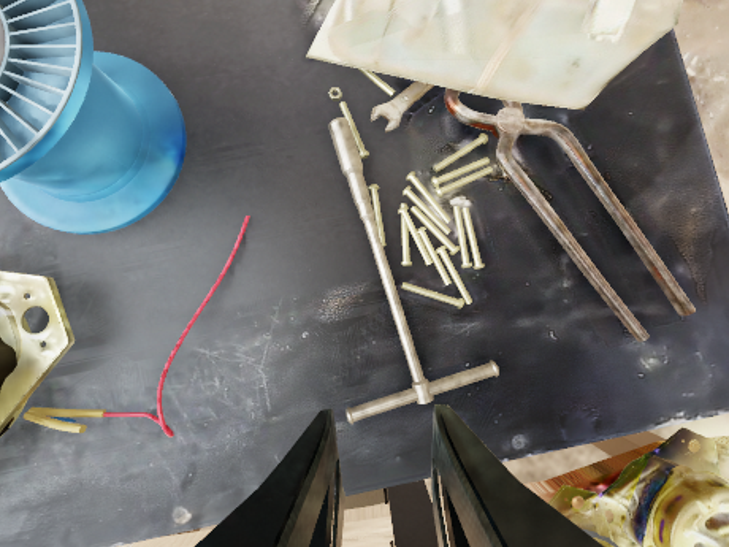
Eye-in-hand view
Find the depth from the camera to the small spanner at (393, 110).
24.5 centimeters

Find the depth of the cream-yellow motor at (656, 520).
39.0 centimeters

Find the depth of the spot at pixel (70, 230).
23.5 centimeters

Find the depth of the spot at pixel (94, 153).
20.2 centimeters

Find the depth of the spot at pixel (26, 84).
15.8 centimeters

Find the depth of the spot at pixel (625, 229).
23.6 centimeters

